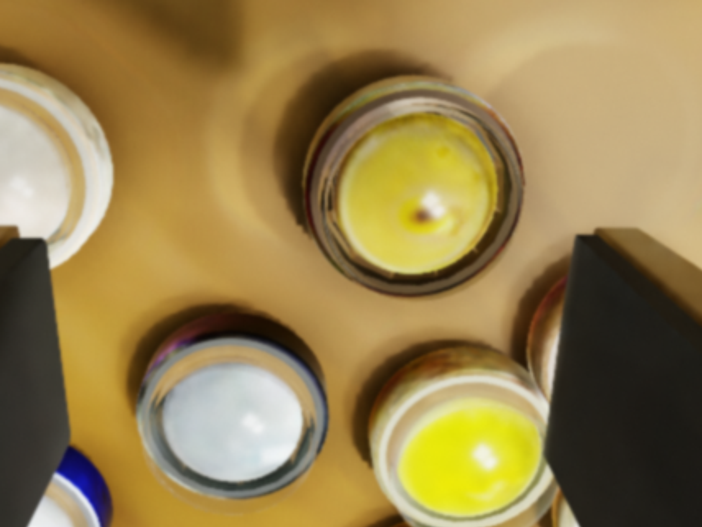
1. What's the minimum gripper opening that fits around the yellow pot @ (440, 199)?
3.4 cm.
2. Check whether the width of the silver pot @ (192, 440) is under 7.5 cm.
Yes.
